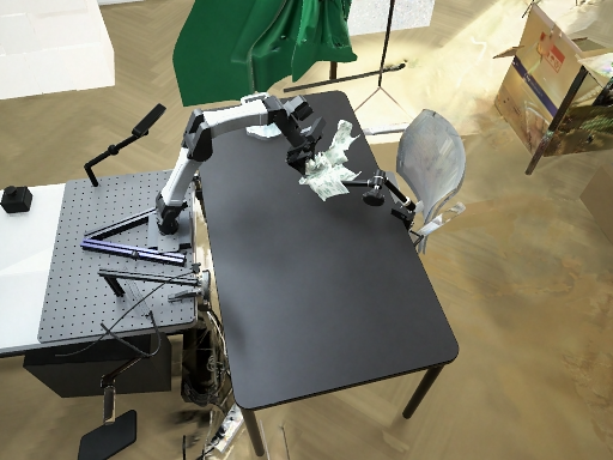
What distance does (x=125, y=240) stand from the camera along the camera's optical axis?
171.6 cm

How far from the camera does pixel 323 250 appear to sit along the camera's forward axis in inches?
67.64

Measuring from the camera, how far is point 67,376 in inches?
76.26

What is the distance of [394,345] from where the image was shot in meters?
1.52

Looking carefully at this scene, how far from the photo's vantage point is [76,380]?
1.97 metres

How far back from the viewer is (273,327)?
154.6 cm

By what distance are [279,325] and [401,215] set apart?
597mm

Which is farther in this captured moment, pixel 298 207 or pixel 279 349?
pixel 298 207

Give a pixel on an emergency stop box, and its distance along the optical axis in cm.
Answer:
(22, 201), 175.9 cm

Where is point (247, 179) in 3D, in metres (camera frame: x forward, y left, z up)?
(1.910, 0.228, 0.195)

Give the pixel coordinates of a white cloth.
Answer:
[337, 159]

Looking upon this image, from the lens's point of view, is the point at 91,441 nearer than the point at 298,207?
No

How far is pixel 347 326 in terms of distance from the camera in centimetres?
155.2

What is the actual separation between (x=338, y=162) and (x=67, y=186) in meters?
1.02

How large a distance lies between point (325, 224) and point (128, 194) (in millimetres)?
734

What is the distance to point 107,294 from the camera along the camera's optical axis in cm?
159.0

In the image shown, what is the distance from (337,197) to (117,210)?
0.80 m

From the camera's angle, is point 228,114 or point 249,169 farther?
point 249,169

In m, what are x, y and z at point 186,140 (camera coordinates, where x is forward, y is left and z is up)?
(1.470, 0.355, 0.264)
